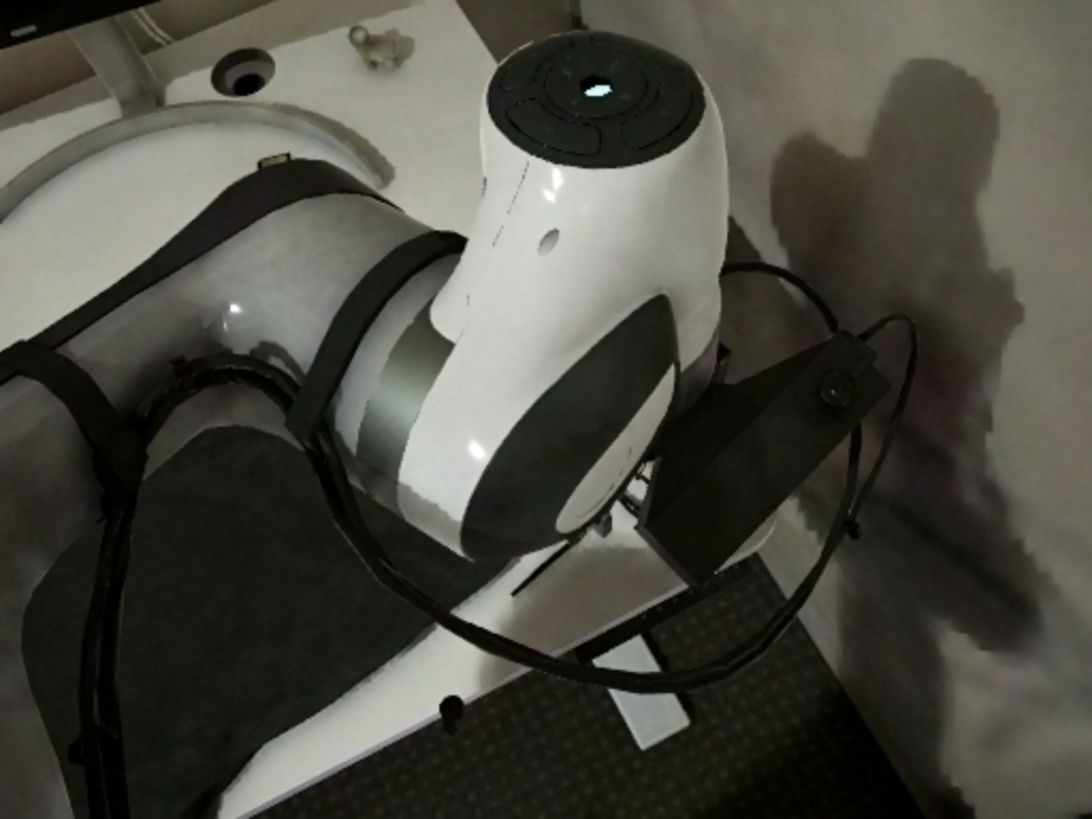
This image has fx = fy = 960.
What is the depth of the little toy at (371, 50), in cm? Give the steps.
Real size ≈ 4.5 cm
Endpoints: (350, 43), (396, 59)
Size in the image = √((396 − 350)² + (59 − 43)²) = 49 px
Depth = focal length × real size / size in the image = 960 × 4.5 / 49 = 88.2 cm
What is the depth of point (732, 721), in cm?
151.9
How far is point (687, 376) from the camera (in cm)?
41.0
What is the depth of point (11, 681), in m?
0.22
